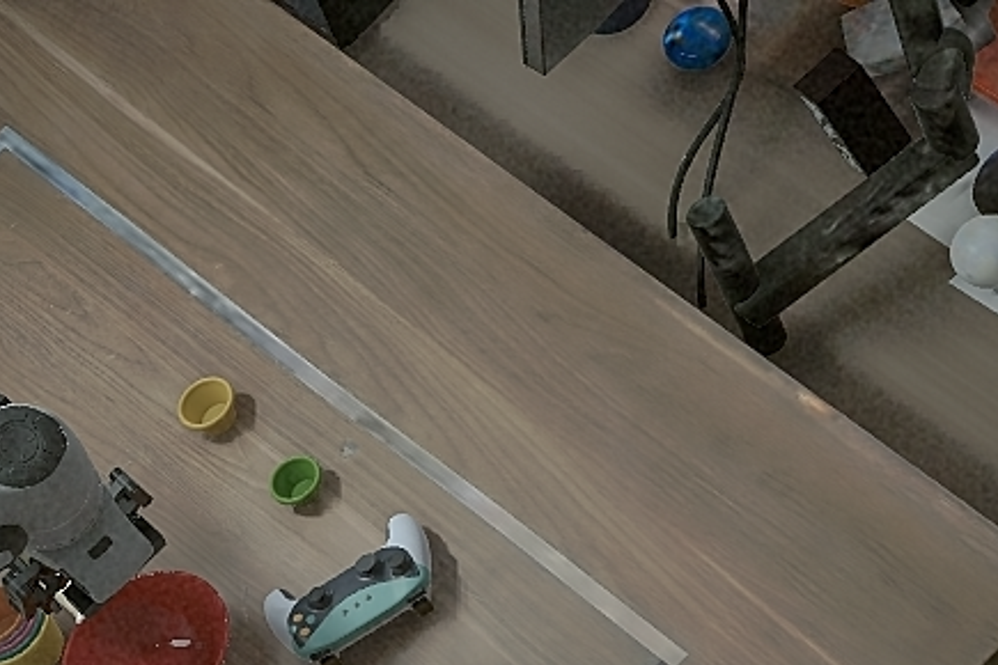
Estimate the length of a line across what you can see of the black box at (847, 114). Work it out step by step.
Real size ≈ 6.2 cm
Endpoints: (826, 130), (880, 91)
Apparent size = sqrt((880 - 826)^2 + (130 - 91)^2) = 67 px
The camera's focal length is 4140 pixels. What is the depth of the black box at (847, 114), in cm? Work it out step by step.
Distance from the camera = focal length * real size / apparent size = 4140 * 6.2 / 67 = 383.1 cm
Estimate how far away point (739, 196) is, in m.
3.95
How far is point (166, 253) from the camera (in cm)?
395.3
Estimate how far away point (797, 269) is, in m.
3.75
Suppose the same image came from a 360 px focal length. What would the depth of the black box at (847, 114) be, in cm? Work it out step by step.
Distance from the camera = focal length * real size / apparent size = 360 * 6.2 / 67 = 33.3 cm
